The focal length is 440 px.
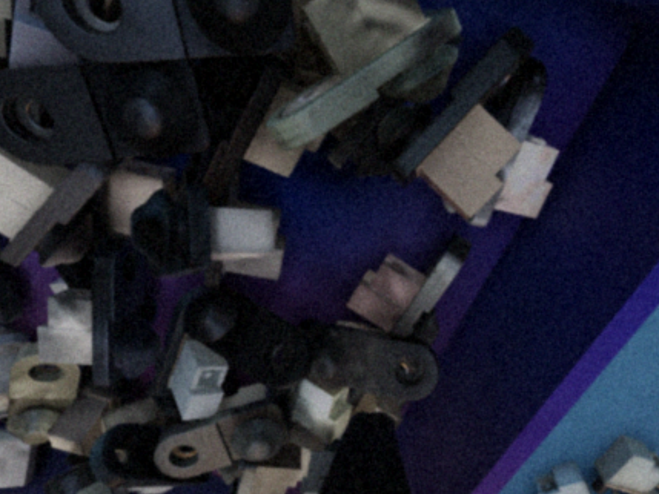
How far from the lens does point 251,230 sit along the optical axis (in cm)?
11.8

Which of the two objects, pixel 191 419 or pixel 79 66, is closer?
pixel 79 66

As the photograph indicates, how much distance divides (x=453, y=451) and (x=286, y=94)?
117mm

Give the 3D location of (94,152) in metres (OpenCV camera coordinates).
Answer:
(-0.052, -0.021, 0.109)

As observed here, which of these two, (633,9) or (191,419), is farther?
(191,419)

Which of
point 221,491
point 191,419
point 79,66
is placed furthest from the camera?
point 221,491

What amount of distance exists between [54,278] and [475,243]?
15.7 centimetres

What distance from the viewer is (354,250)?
0.156 meters

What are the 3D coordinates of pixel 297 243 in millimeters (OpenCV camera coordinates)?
(-10, -1, 158)

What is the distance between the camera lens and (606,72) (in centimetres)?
12.0

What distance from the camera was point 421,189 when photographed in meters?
0.143

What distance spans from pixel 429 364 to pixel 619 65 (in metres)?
0.104

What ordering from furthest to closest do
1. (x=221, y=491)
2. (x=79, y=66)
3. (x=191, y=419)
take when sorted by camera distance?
(x=221, y=491) > (x=191, y=419) > (x=79, y=66)

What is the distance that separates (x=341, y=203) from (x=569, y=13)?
0.085m

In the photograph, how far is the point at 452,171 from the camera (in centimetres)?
10.6

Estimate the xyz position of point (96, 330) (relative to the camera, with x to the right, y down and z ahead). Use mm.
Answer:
(-68, 25, 139)

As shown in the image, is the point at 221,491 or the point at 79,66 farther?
the point at 221,491

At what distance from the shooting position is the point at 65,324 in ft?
0.471

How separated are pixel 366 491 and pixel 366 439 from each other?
0.043ft

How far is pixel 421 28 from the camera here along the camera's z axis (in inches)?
3.55

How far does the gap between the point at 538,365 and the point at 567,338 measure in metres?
0.012

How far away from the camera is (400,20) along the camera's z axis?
0.303 ft

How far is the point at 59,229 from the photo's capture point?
0.129 metres
